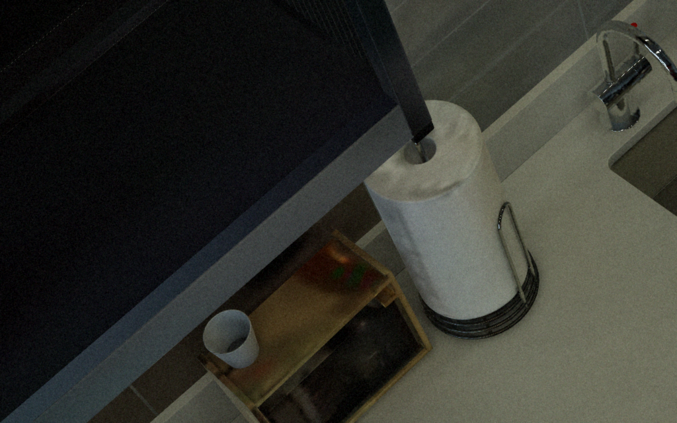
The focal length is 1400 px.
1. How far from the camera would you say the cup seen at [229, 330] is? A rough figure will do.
1.8 metres, roughly.
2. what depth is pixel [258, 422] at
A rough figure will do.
1.7 metres or so.
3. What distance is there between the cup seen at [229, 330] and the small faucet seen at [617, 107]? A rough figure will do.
~0.7 metres
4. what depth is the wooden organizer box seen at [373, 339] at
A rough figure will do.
About 1.8 metres.
